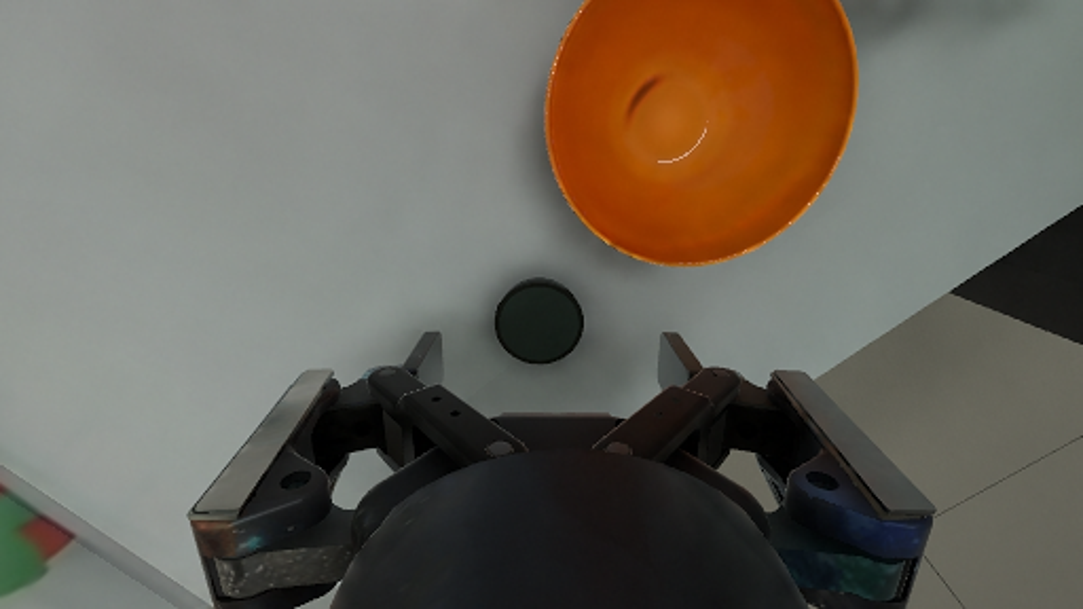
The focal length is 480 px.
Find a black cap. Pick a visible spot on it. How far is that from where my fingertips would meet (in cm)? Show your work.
Where the fingertips would meet: at (550, 341), depth ≈ 20.2 cm
Black cap: at (546, 320), depth ≈ 24.7 cm
Forward = object depth - fingertip depth = 24.7 - 20.2 = 4.5 cm
Right of the fingertips ≈ -0.1 cm
Down from the fingertips ≈ -0.8 cm
Distance = √(forward² + right² + down²) = √(4.5² + (-0.1)² + (-0.8)²) = 4.6 cm
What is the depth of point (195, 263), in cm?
24.9
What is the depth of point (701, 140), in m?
0.224
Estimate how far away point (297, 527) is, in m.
0.094
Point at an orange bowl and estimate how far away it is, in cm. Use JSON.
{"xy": [749, 83], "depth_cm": 20.7}
